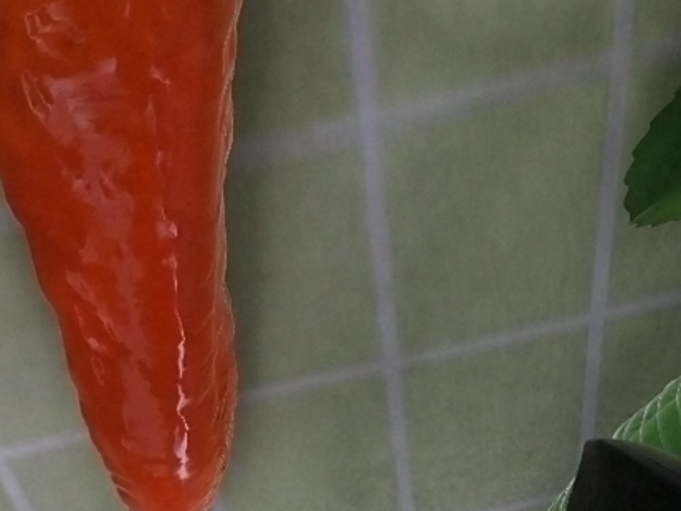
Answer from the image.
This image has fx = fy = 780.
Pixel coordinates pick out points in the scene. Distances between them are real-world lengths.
the spot at pixel (139, 273)–the spot at pixel (90, 316) distance: 0.4 in.
d(the spot at pixel (476, 260), the spot at pixel (93, 280)): 2.8 in.
the spot at pixel (210, 157) depth from viewpoint: 3.8 in.
the spot at pixel (90, 316) depth (from camera): 4.1 in.
depth at the spot at pixel (93, 280): 3.9 in.
the spot at pixel (280, 161) distance from viewpoint: 5.0 in.
